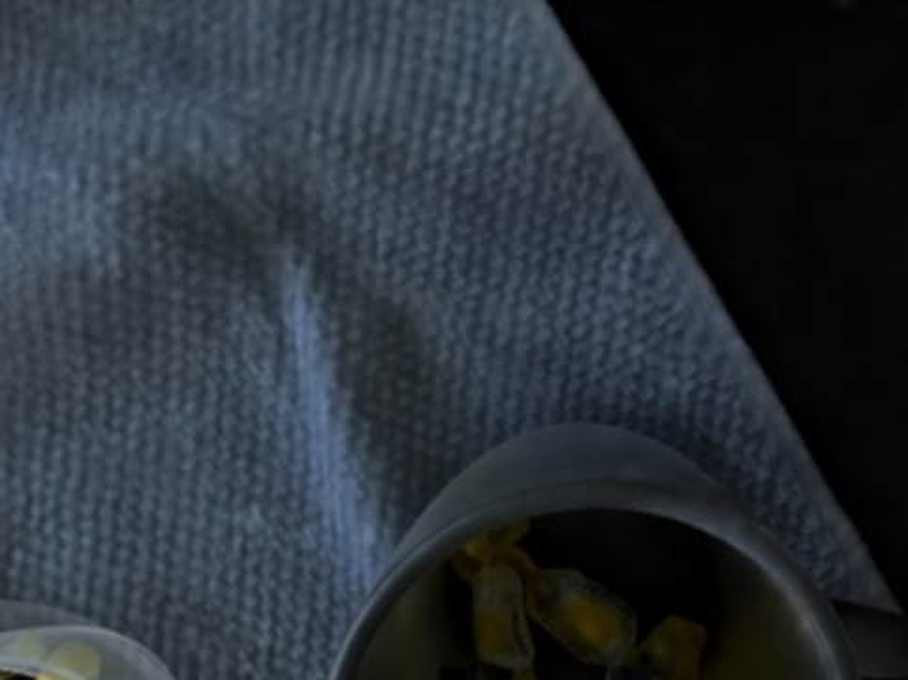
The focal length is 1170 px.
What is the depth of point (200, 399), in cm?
28.7
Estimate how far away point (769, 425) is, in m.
0.29
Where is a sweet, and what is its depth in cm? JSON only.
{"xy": [572, 622], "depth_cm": 26.7}
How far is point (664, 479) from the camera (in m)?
0.19
